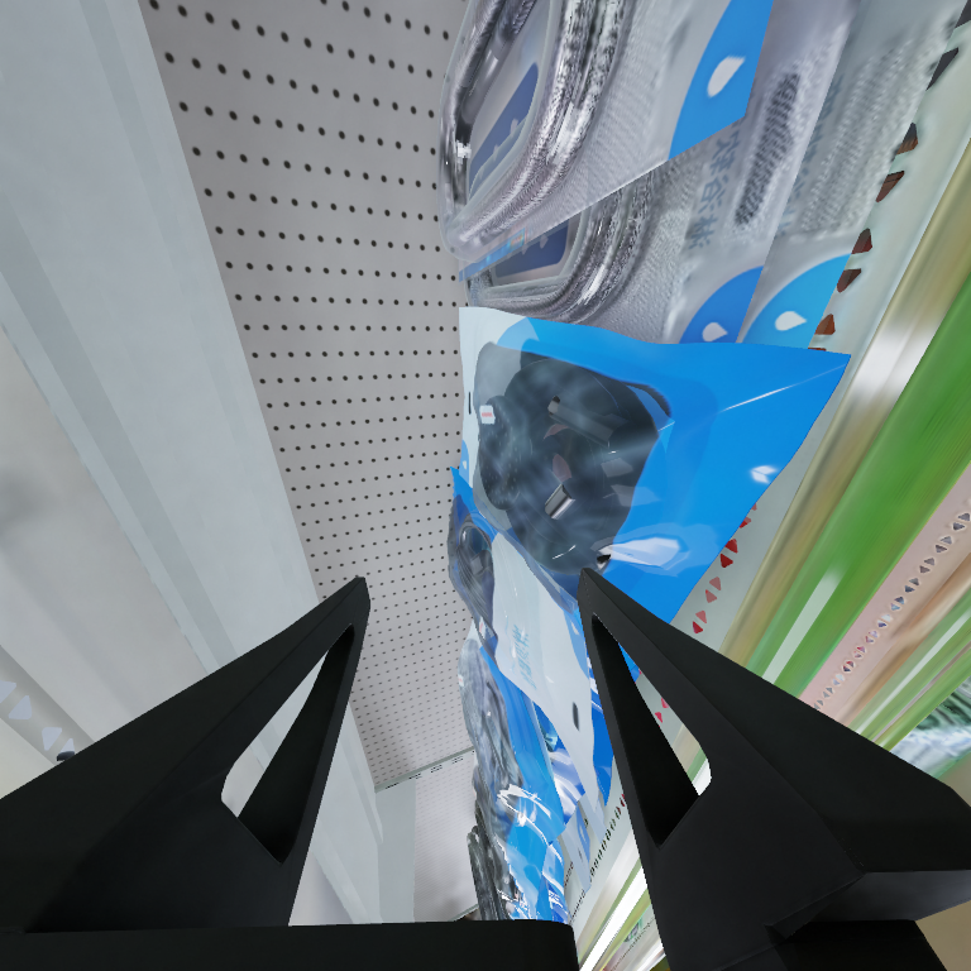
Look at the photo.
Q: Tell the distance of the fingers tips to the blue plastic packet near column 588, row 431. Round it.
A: 0.07 metres
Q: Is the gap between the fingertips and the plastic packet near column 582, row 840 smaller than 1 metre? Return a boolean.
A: true
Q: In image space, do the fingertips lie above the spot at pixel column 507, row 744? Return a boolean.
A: true
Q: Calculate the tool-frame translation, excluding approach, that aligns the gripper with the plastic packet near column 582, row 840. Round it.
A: 0.11 metres right, 0.42 metres down
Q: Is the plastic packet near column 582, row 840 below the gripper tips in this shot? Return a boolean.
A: true
